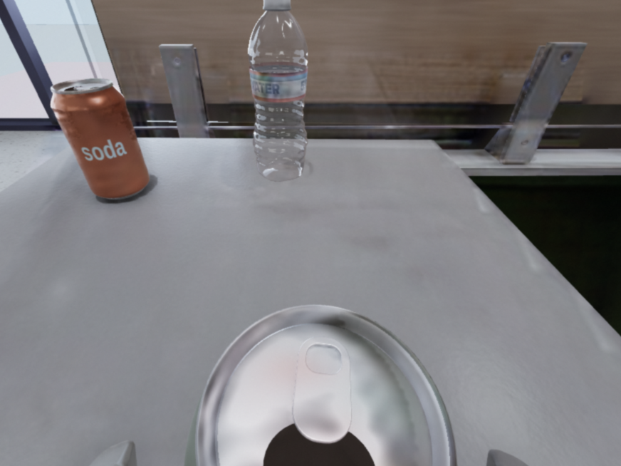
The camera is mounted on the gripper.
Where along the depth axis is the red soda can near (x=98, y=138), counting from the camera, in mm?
Roughly 280 millimeters.
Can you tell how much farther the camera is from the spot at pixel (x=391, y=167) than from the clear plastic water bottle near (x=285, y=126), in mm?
Just about 90 millimeters.
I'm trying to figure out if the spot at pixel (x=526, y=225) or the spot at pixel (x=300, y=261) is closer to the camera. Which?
The closer one is the spot at pixel (x=300, y=261).
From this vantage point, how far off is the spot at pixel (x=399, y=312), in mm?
Around 234 millimeters.
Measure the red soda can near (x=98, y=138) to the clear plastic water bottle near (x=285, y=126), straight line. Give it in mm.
Roughly 193 millimeters in a straight line.
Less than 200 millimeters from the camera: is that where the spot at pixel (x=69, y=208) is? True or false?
false
